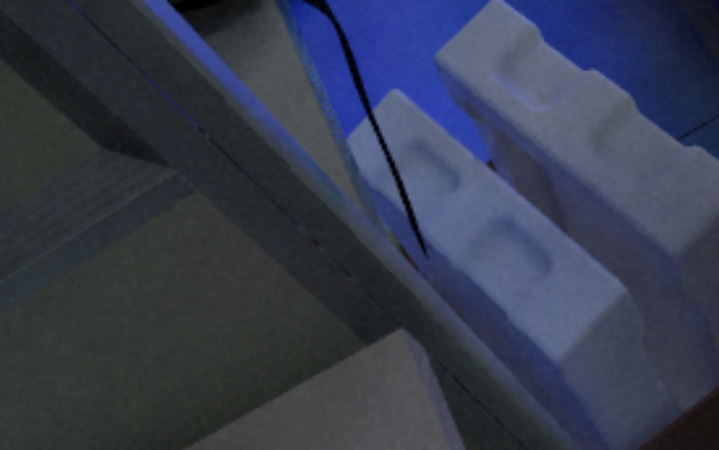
[INFO] the point at x=704, y=142 depth: 58 in
[INFO] spatial distance the point at x=126, y=396 to the point at x=186, y=213: 5 in
[INFO] the point at x=186, y=213 distance from viewpoint: 22 in
[INFO] depth reading for the point at x=90, y=244: 21 in
